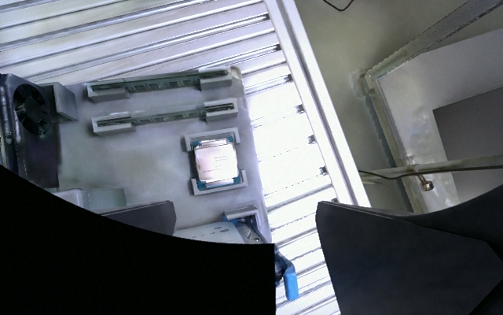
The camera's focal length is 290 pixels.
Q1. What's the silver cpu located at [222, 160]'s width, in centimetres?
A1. 4 cm

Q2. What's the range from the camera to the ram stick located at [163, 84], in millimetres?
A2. 308 mm

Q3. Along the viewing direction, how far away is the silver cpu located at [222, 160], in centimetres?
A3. 31 cm

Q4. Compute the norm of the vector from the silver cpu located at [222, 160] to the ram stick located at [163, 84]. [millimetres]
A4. 101 mm

